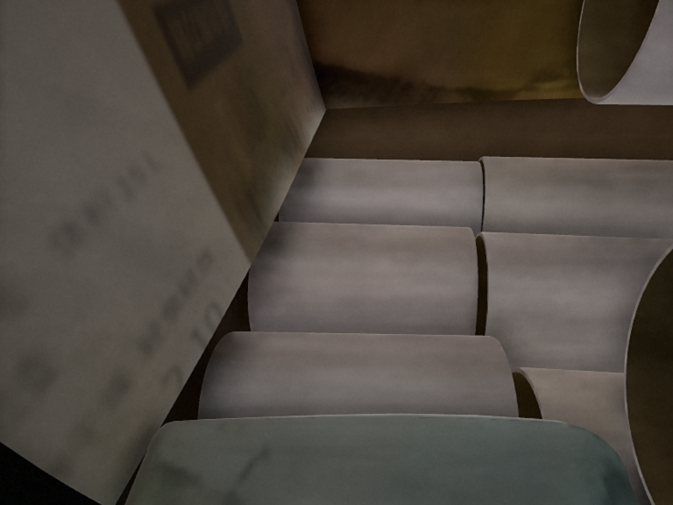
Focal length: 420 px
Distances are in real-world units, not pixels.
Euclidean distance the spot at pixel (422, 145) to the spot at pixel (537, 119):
4.3cm
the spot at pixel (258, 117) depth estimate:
10.1cm
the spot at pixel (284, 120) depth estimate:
11.6cm
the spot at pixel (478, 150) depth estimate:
17.2cm
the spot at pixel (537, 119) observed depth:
16.1cm
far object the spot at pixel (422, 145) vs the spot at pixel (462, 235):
The spot at pixel (422, 145)
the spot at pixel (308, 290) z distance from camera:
11.6cm
